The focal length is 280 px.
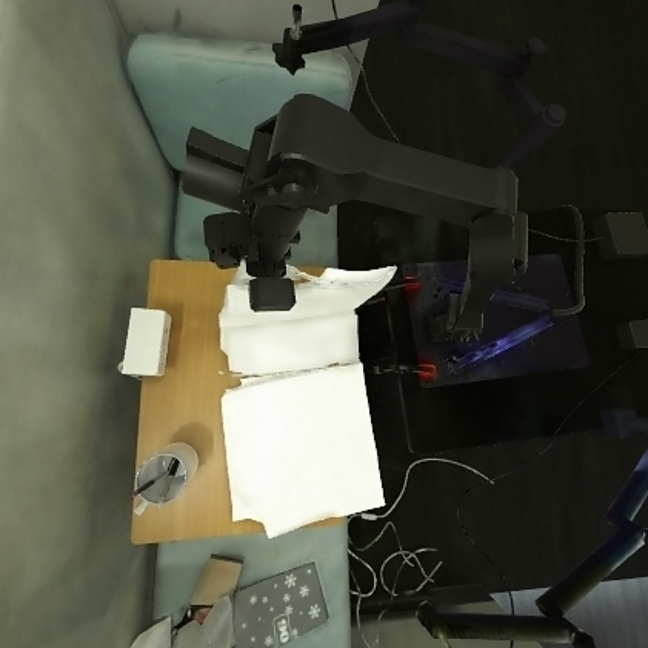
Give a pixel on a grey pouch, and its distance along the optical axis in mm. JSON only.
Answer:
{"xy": [279, 605], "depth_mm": 789}

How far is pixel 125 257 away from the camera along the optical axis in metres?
0.72

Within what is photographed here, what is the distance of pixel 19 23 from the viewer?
0.43m

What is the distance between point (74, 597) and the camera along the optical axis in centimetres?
50.1

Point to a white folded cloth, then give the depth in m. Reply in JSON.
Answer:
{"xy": [293, 467], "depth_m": 0.647}

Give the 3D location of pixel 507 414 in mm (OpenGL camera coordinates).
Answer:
(432, -223, -701)

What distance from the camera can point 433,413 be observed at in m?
0.67

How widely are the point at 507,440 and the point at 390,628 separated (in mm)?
1080

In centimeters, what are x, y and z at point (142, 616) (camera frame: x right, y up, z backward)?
(-57.0, -91.3, -77.6)

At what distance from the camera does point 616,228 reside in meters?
0.84

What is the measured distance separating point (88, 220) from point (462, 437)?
96.5 centimetres

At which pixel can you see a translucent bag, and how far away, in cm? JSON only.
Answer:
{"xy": [207, 645], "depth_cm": 66.0}

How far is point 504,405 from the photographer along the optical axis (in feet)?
2.31

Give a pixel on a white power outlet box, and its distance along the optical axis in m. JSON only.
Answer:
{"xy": [150, 324], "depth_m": 0.568}

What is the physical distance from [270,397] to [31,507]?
45.3 centimetres

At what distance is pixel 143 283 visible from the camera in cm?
82.8

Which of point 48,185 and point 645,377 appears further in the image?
point 645,377

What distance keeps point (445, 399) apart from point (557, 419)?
0.964ft

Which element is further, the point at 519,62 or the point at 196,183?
the point at 519,62

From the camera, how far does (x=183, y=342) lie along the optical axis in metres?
0.65

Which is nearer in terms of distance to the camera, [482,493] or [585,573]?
[585,573]

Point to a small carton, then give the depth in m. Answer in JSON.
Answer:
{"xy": [222, 584], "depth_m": 0.763}
